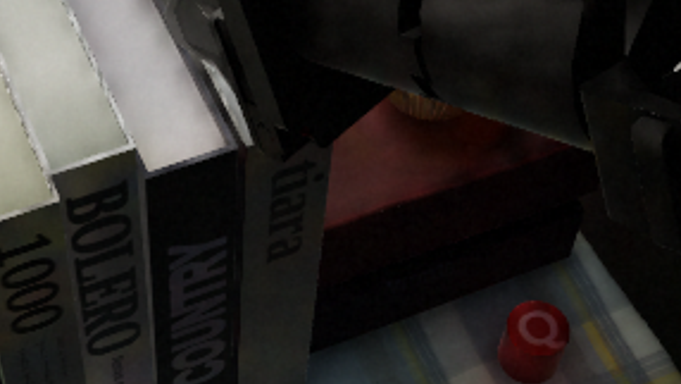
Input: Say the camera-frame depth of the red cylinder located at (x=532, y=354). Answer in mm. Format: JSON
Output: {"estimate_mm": 726}
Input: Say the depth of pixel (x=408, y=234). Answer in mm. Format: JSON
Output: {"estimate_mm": 712}
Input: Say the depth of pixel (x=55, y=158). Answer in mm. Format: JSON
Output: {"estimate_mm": 518}
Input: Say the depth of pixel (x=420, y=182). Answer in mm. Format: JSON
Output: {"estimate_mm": 691}
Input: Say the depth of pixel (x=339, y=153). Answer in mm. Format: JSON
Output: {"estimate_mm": 696}
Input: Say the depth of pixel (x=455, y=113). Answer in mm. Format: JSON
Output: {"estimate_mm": 707}
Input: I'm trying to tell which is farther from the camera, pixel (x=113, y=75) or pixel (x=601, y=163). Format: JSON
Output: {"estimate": "pixel (x=113, y=75)"}
